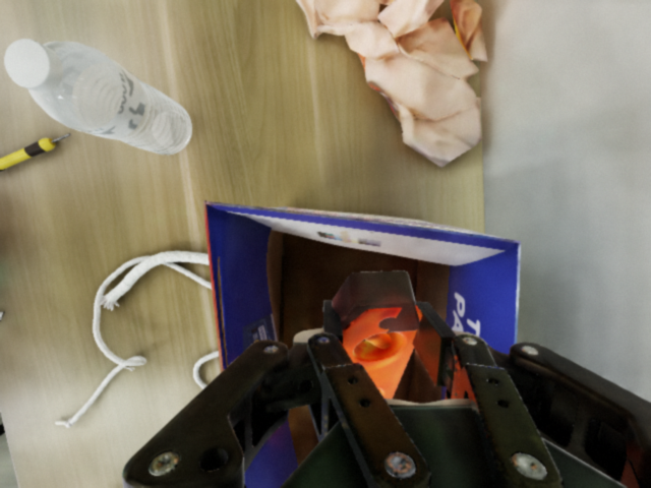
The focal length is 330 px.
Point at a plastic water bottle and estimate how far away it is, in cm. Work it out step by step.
Location: (120, 94)
Edge pixels: (100, 137), (125, 68)
Size in pixels = √((125 − 100)² + (137 − 68)²) = 73 px
Actual size ≈ 5.8 cm
Depth = focal length × actual size / size in pixels = 330 × 5.8 / 73 = 26.2 cm
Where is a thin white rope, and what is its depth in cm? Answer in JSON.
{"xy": [134, 361], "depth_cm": 38.9}
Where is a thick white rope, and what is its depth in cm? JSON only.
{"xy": [172, 257], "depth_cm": 39.2}
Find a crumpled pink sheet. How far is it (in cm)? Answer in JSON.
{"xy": [439, 104], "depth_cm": 34.6}
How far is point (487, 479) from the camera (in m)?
0.07
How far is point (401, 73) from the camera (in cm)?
32.9
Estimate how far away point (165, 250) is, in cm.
40.9
